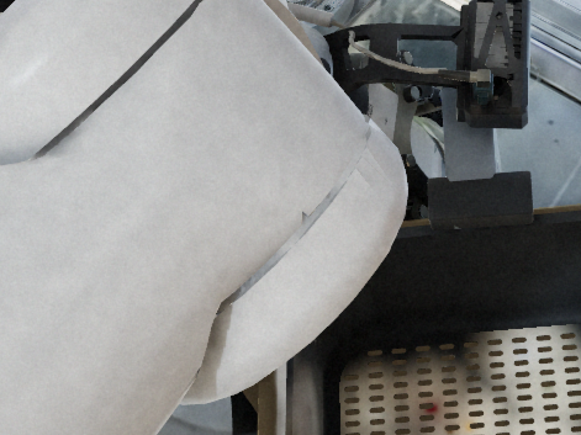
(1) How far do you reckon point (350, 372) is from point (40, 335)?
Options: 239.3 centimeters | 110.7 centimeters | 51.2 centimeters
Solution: 51.2 centimeters
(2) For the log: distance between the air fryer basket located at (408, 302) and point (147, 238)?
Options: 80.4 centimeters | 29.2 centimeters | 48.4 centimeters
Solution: 48.4 centimeters
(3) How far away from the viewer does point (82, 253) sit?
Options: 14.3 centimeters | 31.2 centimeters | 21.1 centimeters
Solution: 31.2 centimeters
